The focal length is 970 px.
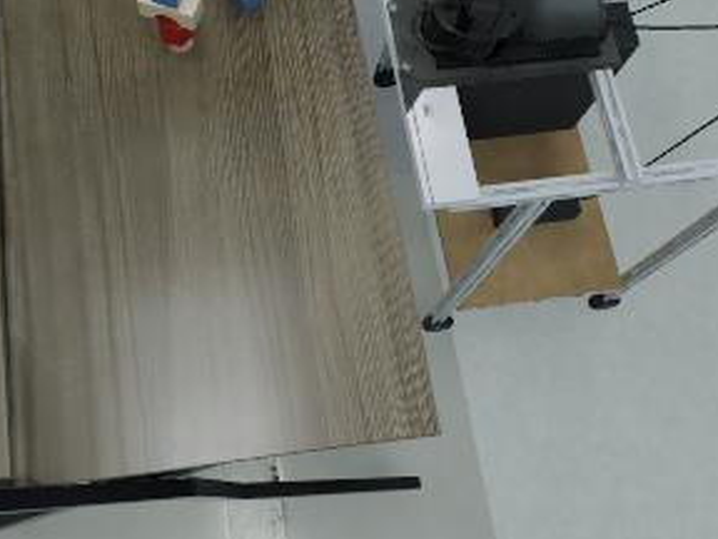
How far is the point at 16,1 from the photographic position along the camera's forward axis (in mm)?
1050

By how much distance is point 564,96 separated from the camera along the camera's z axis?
61.08 inches

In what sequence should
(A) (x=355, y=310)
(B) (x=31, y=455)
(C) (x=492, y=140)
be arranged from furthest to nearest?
(C) (x=492, y=140)
(A) (x=355, y=310)
(B) (x=31, y=455)

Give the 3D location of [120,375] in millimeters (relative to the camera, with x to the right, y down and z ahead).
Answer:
(-234, 104, 953)

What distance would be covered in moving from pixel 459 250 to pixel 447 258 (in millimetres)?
25

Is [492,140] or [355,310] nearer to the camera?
[355,310]

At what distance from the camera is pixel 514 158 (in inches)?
66.04

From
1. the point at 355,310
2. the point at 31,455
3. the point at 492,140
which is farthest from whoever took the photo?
the point at 492,140

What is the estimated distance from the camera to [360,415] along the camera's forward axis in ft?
3.194

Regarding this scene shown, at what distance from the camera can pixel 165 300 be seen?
979 mm

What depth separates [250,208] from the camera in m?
1.017

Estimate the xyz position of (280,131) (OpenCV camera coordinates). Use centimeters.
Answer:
(-8.5, -15.0, 104.6)

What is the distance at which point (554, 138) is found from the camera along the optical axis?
169.7cm

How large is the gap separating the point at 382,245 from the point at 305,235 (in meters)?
0.081

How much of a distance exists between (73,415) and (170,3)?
41.9 cm

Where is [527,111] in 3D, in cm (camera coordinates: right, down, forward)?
(27.0, -25.6, 158.4)

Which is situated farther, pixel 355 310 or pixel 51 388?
pixel 355 310

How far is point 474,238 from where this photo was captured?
162.8cm

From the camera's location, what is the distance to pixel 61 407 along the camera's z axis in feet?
3.076

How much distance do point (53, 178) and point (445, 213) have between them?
2.580 ft

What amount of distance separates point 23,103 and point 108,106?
0.093m

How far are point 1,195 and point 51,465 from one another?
0.281m

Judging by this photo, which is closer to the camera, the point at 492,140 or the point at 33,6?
the point at 33,6
